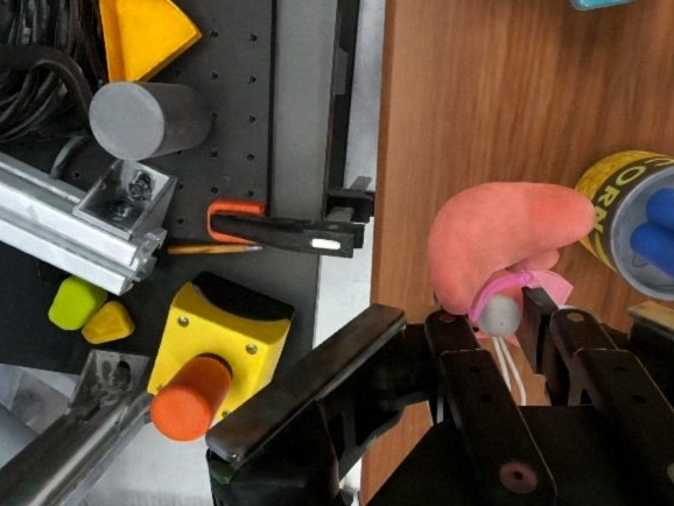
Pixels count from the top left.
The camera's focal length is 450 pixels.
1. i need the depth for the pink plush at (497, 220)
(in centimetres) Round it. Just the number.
13
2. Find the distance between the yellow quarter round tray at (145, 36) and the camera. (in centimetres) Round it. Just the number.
29
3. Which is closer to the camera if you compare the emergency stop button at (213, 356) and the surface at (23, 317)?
emergency stop button at (213, 356)
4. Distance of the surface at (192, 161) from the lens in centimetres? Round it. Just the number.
32
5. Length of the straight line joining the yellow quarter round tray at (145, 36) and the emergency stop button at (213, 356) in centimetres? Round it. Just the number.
21
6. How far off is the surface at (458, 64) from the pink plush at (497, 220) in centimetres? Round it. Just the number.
15
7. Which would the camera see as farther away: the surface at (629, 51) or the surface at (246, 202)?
surface at (246, 202)
